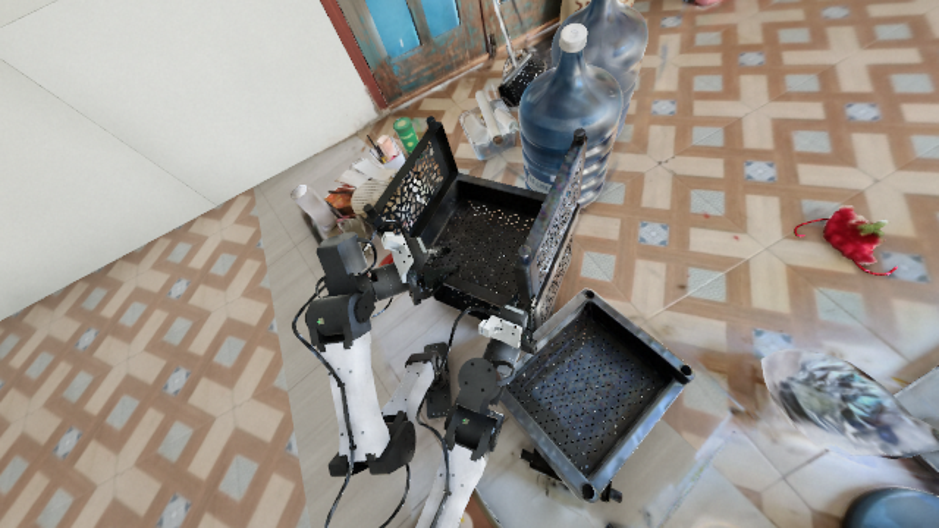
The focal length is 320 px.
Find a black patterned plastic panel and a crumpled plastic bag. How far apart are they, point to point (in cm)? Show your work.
Black patterned plastic panel: pixel (524, 276), depth ≈ 50.0 cm
Crumpled plastic bag: pixel (854, 420), depth ≈ 58.3 cm
Offset in the image plane ≈ 67.9 cm
Depth offset = 58.3 - 50.0 = 8.3 cm
Total distance = √(offset in the image plane² + depth offset²) = √(67.9² + 8.3²) = 68.4 cm
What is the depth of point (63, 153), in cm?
109.9
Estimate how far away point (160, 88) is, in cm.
108.6
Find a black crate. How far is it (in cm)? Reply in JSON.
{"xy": [600, 316], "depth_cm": 79.3}
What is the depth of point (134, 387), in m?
1.111
